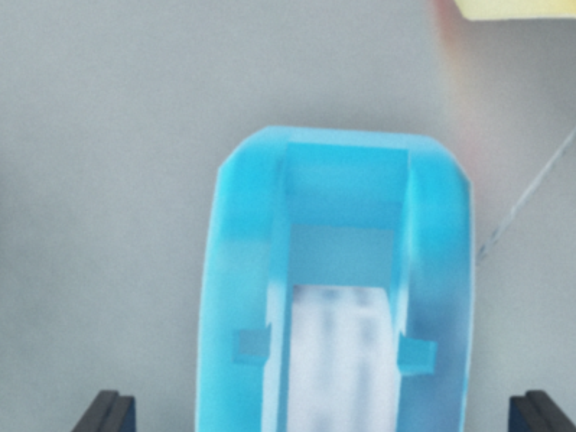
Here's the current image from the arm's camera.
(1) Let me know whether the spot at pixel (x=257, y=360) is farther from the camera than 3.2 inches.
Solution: Yes.
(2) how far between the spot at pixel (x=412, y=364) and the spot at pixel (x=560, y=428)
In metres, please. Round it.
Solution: 0.03 metres.
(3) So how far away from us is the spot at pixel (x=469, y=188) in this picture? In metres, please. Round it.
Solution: 0.15 metres.
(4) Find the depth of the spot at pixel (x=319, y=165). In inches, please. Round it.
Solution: 6 inches.
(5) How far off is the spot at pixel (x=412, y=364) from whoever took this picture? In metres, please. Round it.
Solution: 0.15 metres.
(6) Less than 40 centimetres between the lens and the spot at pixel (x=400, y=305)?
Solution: Yes.
